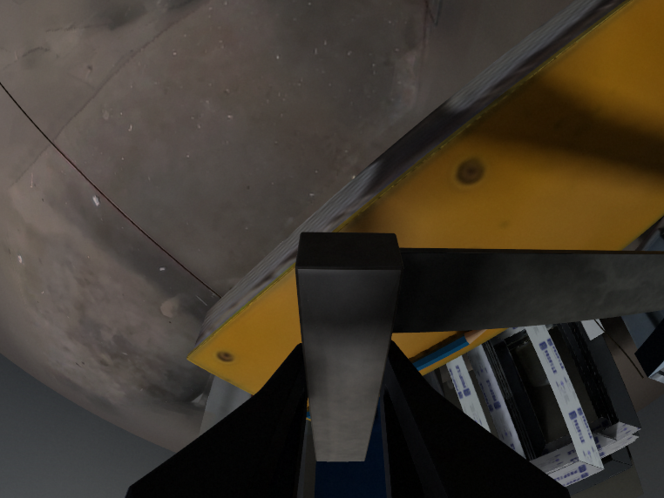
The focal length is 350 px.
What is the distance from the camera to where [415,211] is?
5.50 inches

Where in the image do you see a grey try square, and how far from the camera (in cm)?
[412,292], 8.7 cm

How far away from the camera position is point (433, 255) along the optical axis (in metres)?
0.08

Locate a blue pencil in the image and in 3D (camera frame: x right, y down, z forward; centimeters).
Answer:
(423, 363), at (5.3, 6.7, 19.1)

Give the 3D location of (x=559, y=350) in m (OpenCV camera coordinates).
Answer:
(1.173, 0.529, 1.481)

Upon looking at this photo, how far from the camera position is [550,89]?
4.10 inches

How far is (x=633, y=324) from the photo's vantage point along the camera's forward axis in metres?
0.70

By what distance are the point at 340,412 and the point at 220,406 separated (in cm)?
141.0

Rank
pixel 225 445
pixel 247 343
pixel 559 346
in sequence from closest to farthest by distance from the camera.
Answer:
pixel 225 445
pixel 247 343
pixel 559 346

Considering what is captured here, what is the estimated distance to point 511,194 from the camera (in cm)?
13.2

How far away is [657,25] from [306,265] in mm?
171

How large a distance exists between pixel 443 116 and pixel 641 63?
97mm

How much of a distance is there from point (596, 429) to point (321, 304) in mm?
1665

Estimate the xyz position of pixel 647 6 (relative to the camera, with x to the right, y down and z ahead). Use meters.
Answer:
(0.127, -0.100, 0.074)

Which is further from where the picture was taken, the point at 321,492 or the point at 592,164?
the point at 321,492

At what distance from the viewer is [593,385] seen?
112.5 centimetres

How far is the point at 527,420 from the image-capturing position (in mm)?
1255

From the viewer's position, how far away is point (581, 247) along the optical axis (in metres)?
0.15

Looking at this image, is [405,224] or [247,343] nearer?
[405,224]
